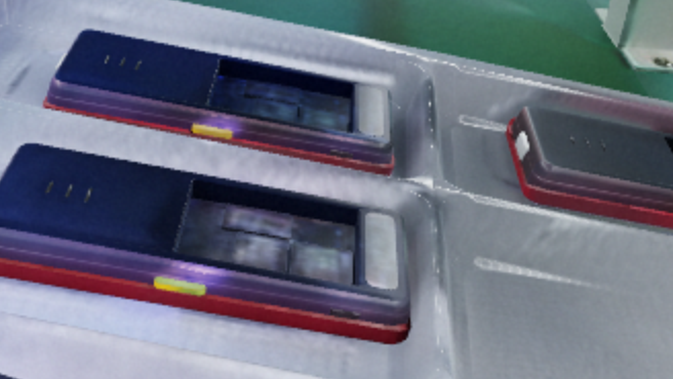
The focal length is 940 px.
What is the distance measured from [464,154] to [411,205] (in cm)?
6.9

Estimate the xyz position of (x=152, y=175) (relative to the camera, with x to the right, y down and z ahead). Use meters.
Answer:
(-0.053, -0.004, 0.267)

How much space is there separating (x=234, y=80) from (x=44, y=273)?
129mm

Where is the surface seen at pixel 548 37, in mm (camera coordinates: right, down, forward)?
(139, -100, 645)

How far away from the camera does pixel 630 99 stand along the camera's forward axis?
0.368 metres

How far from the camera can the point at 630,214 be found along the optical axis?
0.323 meters

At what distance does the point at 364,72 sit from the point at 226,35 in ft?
0.177

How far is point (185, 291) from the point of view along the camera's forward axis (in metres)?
0.237

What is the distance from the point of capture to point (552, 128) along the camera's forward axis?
34.3 centimetres

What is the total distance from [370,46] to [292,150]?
7.2 cm

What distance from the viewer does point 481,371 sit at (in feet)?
0.806

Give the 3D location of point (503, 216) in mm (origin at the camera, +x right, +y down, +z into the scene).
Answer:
(49, 8, 284)

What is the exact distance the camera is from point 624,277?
29.0 cm

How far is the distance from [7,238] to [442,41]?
0.436 metres

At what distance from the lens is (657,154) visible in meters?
0.343

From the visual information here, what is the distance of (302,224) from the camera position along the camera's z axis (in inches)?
10.77

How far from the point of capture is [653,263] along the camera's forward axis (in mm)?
288
